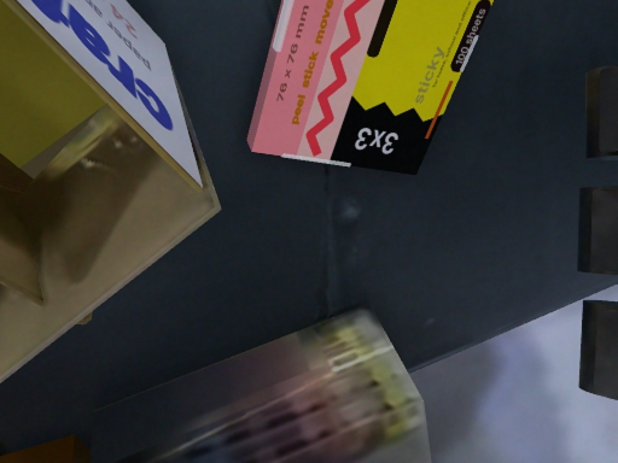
For the point at column 284, row 429 versus the point at column 101, row 267, the deeper object is the point at column 284, row 429.
Judging by eye, the point at column 16, row 264 is 0.151 metres from the camera.
From the lens, the point at column 31, row 69 is about 0.160 metres away.
